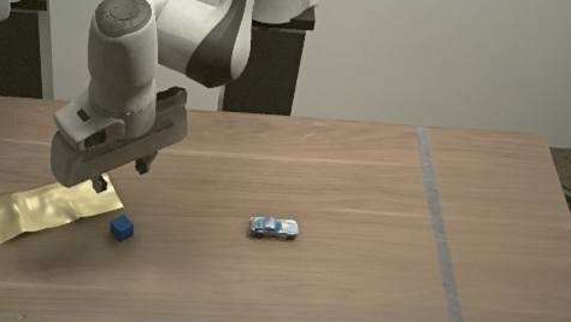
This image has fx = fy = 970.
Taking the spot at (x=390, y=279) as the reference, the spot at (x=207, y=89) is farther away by 1.34 metres.
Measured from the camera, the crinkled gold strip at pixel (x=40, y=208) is 1.44 metres away.
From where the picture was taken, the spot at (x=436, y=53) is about 2.72 metres away.
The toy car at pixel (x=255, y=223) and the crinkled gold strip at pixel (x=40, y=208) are 0.33 metres apart.
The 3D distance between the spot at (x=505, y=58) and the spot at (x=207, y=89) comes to 0.84 metres.
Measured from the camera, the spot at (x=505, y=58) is 2.75 metres away.
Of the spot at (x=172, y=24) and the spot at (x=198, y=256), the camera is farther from the spot at (x=198, y=256).
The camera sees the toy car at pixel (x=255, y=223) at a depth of 1.46 metres.
